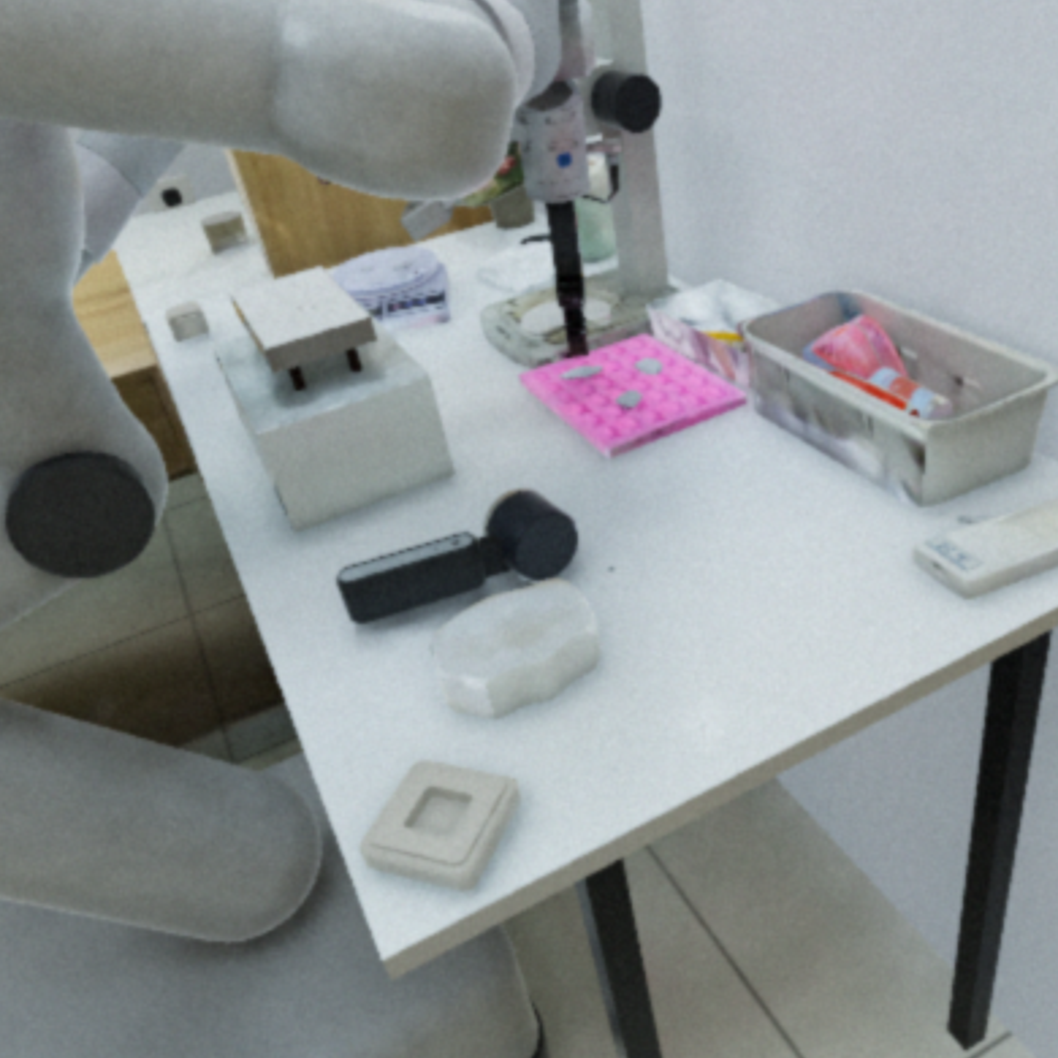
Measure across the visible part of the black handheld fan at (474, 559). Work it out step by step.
Actual span ≈ 17.2 cm
Edge pixels: (350, 618), (569, 516)
Apparent span = sqrt((569 - 350)^2 + (618 - 516)^2) = 242 px
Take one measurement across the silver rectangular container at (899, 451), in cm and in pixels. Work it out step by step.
Actual span ≈ 24.9 cm
Edge pixels: (746, 344), (1033, 453)
Apparent span = sqrt((1033 - 746)^2 + (453 - 344)^2) = 307 px
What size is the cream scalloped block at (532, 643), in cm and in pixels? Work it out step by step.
Actual span ≈ 10.6 cm
Edge pixels: (437, 677), (596, 621)
Apparent span = sqrt((596 - 437)^2 + (677 - 621)^2) = 169 px
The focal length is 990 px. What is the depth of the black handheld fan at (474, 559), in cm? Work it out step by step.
Distance from the camera = focal length * actual span / apparent span = 990 * 17.2 / 242 = 70.4 cm
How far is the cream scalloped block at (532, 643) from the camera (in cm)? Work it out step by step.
Distance from the camera = focal length * actual span / apparent span = 990 * 10.6 / 169 = 62.1 cm
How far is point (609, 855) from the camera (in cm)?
54.0
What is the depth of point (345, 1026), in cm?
99.6
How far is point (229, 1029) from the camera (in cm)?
101.2
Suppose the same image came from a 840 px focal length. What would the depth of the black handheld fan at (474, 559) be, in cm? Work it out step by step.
Distance from the camera = focal length * actual span / apparent span = 840 * 17.2 / 242 = 59.7 cm
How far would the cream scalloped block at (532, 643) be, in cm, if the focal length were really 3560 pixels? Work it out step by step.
Distance from the camera = focal length * actual span / apparent span = 3560 * 10.6 / 169 = 223.3 cm
